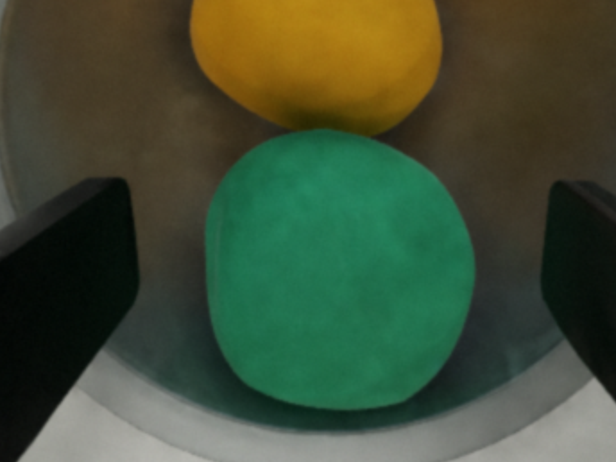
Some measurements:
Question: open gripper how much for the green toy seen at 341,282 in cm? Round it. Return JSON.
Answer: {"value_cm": 6}

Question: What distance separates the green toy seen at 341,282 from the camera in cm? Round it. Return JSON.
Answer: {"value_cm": 10}

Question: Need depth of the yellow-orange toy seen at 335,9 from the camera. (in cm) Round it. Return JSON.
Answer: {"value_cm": 11}

